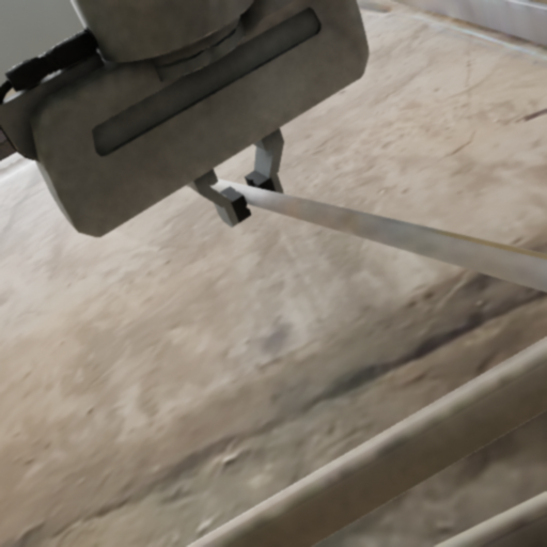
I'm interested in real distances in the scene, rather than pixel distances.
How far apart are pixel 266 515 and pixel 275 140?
23.1 cm

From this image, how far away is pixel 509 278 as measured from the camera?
0.652 ft

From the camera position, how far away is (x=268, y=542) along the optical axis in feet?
0.70

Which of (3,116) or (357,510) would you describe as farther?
(3,116)

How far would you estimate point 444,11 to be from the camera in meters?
0.68

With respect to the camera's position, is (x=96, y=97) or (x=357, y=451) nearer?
(x=357, y=451)

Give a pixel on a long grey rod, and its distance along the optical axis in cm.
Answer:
[392,234], 25.0 cm

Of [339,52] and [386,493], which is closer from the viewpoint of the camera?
[386,493]

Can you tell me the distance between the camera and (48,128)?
0.974ft

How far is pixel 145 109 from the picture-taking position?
0.32 metres

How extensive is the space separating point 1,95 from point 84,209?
0.07m

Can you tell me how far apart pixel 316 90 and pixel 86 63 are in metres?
0.13

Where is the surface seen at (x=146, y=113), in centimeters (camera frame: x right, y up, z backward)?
(-6.5, 8.2, -32.1)

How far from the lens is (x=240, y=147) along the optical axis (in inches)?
14.03

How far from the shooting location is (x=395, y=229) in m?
0.25

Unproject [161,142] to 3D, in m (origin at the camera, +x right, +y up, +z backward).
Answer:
(-0.058, 0.068, -0.329)

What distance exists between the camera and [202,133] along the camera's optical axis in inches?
13.35

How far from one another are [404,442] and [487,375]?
35 mm
